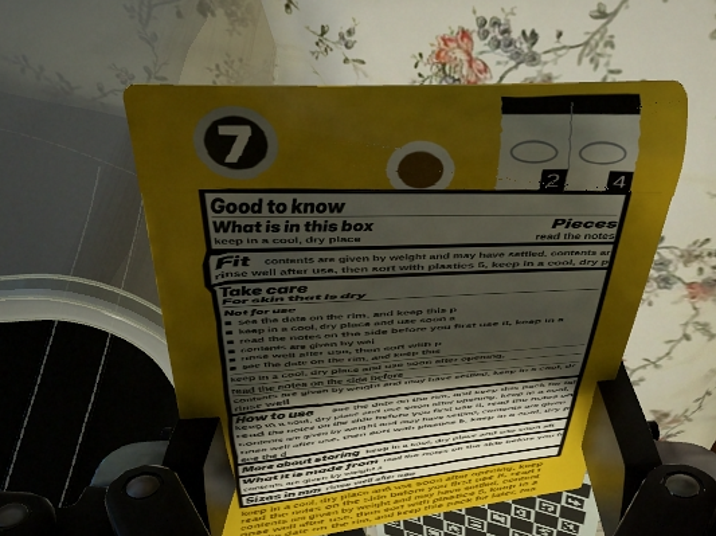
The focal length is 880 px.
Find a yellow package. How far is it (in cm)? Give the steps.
Position in the image: (403, 298)
Endpoints: (161, 310), (637, 308)
Apparent size = sqrt((637 - 161)^2 + (310 - 308)^2) = 476 px
Physical size: about 7.8 cm
Distance from the camera = focal length * physical size / apparent size = 880 * 7.8 / 476 = 14.4 cm
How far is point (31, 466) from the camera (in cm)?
37.7
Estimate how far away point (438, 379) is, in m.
0.157
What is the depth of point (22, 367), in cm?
39.4
